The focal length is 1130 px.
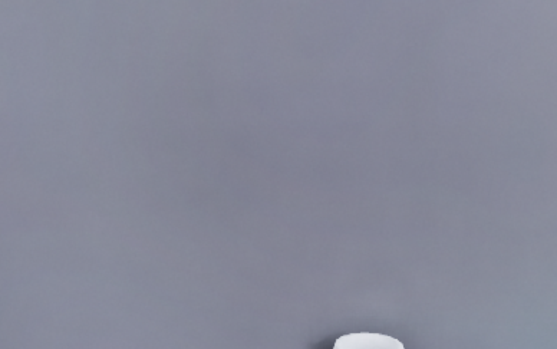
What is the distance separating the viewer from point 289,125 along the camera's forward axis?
149mm

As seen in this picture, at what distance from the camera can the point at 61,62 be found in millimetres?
148

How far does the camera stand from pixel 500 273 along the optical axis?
0.501ft

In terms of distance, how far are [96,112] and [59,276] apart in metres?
0.024

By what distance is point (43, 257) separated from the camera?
0.504ft

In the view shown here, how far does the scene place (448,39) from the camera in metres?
0.146

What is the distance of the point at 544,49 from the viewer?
5.76 inches

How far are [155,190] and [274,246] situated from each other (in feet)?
0.058

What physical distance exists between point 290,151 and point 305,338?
2.6 centimetres

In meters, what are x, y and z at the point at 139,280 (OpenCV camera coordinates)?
(-0.019, 0.015, 0.154)

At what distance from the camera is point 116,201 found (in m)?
0.152

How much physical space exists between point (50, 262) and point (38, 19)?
0.108ft

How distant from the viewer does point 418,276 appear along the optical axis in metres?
0.153

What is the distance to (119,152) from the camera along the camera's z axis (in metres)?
0.150

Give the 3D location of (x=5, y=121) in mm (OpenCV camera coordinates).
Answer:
(-36, -7, 150)

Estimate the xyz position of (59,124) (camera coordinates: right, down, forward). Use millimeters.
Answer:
(-29, -7, 150)
